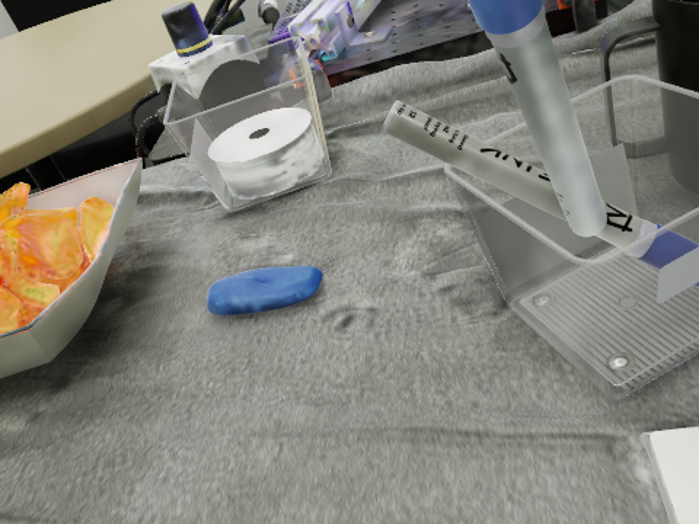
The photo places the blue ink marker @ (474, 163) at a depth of 273 mm.
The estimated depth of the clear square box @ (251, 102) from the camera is 440 mm.
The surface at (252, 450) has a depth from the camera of 302 mm.
